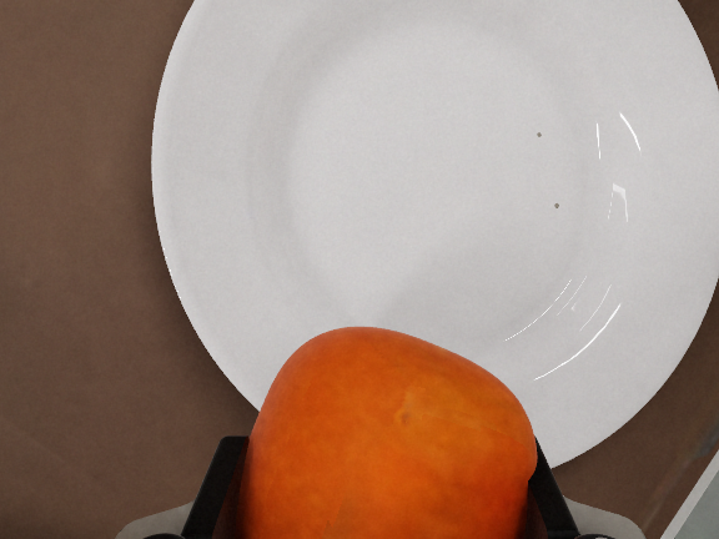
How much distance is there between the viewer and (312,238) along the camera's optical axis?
0.821 feet

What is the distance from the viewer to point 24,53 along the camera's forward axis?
0.756 ft

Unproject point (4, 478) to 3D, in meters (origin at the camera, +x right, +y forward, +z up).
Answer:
(-0.122, 0.229, -0.072)

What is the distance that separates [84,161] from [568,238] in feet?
0.630

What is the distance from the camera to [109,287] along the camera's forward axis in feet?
0.780

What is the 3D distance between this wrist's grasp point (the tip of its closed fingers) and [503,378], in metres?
0.110

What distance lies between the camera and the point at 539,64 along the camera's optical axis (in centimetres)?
27.3

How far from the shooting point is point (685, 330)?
0.262 metres

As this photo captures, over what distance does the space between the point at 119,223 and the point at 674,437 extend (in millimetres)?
256

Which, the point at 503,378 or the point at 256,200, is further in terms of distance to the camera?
the point at 503,378

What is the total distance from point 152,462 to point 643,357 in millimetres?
192

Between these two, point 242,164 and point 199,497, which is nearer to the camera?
point 199,497

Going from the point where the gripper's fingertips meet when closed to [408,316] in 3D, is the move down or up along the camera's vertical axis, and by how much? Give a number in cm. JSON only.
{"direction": "up", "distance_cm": 2.8}

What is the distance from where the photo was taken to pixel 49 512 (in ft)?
0.765

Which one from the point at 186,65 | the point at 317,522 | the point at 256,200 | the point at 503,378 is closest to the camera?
the point at 317,522

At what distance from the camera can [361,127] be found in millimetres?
255

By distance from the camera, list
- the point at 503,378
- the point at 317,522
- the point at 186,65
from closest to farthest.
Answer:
the point at 317,522
the point at 186,65
the point at 503,378

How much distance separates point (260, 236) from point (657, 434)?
0.202m

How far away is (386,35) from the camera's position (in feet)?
0.843

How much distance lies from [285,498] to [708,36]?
0.294 m

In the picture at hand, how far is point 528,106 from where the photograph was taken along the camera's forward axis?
0.273m

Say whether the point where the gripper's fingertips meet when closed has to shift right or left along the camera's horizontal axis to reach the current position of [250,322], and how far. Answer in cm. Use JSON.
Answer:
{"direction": "left", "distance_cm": 4.1}

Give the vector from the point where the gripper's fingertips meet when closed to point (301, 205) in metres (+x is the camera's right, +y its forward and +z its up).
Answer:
(-0.026, 0.087, 0.071)

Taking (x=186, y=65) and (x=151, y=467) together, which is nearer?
(x=186, y=65)

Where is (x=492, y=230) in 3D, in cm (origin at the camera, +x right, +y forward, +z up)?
(5.4, 26.9, 1.6)

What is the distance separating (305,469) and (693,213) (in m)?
0.214

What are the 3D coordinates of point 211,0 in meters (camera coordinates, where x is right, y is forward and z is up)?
(-0.047, 0.213, 0.086)
